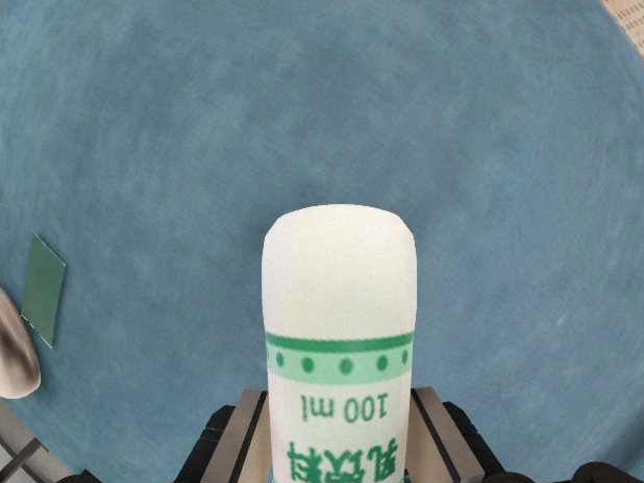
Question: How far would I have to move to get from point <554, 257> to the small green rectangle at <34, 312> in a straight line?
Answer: approximately 36.5 cm

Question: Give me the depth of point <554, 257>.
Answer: approximately 13.4 cm

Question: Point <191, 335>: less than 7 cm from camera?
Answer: no

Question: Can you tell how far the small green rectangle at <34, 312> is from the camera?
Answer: approximately 15.6 cm

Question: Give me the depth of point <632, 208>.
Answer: approximately 12.5 cm

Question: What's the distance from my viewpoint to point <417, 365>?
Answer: approximately 14.8 cm

